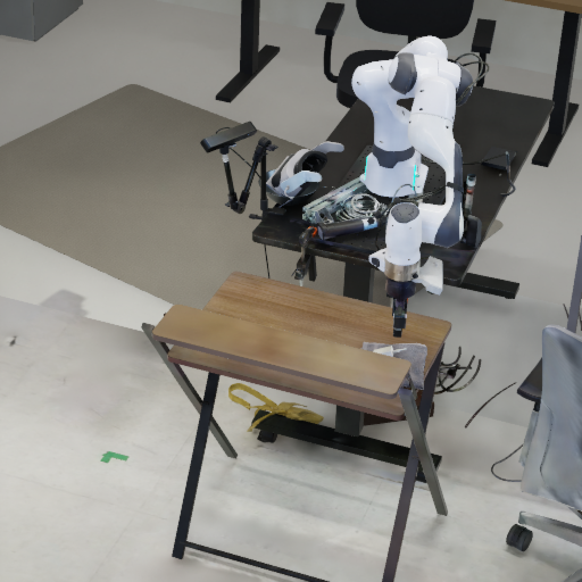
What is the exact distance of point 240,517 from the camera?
4619 mm

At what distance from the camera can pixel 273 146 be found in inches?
173.86

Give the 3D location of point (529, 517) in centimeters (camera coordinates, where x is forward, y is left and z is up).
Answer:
(449.9, -66.9, -63.7)

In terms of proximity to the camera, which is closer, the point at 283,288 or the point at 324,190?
the point at 283,288

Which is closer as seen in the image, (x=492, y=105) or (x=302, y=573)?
(x=302, y=573)

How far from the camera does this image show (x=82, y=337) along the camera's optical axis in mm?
5364

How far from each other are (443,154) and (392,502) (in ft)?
4.024

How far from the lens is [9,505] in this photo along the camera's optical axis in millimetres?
4626

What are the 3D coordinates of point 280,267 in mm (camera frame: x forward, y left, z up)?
(5780, 39, 84)

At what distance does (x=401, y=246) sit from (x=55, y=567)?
1380 millimetres

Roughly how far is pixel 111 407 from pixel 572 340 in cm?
181.0

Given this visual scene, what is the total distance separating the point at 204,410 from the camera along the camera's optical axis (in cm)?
440.2

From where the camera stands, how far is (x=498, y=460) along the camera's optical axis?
192.48 inches

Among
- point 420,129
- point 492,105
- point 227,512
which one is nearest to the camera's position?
point 420,129

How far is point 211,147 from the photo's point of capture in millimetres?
4231

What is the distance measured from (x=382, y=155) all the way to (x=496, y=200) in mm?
397

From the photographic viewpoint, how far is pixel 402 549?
4.532 metres

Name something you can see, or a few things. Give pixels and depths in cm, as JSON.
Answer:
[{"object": "headset", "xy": [291, 179], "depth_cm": 447.6}]
